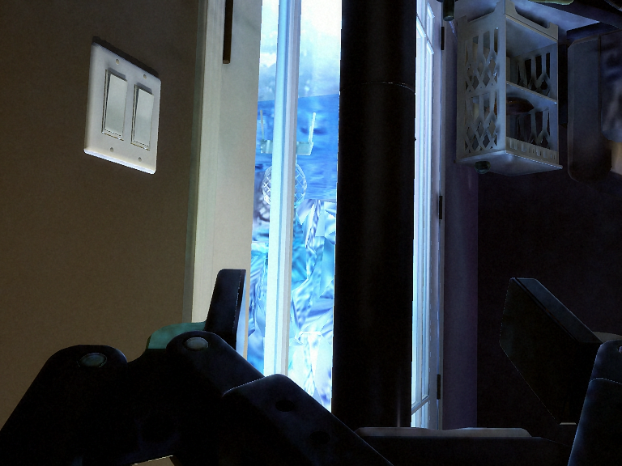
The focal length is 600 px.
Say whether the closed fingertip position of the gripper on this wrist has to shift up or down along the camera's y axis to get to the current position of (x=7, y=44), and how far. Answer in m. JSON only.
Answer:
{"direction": "up", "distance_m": 0.179}

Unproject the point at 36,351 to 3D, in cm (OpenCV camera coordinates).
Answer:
(-24.8, 10.7, 53.7)

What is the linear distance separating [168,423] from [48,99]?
515 millimetres

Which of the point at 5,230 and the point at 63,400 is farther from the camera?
the point at 5,230

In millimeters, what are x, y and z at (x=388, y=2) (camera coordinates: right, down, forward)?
(21, -64, 164)

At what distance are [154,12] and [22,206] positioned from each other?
11.98 inches

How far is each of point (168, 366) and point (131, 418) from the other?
0.036 feet

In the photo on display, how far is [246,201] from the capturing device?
914 millimetres

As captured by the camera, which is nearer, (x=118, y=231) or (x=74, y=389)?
(x=74, y=389)

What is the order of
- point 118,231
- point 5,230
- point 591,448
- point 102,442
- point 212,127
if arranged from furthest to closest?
point 212,127
point 118,231
point 5,230
point 102,442
point 591,448

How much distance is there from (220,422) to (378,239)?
7.5cm

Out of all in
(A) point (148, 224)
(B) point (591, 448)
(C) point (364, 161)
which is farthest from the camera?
(A) point (148, 224)

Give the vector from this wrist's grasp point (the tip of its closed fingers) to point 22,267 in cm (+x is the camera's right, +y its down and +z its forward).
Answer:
(-27.1, 1.4, 35.0)

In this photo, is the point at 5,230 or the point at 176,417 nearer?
the point at 176,417

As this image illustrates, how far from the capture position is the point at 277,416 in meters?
0.089

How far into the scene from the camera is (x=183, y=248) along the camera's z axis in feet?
2.478

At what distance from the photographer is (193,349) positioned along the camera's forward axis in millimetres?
112

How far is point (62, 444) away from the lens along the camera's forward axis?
0.285 feet

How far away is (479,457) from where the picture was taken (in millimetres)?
93

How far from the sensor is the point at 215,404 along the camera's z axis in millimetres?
98

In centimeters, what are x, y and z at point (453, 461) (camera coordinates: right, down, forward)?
(2.2, 3.5, 9.2)

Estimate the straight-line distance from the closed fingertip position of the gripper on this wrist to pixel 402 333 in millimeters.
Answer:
19

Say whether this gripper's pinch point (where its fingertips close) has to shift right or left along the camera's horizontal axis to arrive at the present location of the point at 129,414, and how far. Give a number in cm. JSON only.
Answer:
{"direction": "left", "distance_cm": 5.1}

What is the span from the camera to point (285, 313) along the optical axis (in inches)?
41.42

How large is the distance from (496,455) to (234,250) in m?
0.797

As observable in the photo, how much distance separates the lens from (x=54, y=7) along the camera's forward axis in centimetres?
55.9

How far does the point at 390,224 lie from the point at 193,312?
0.621 m
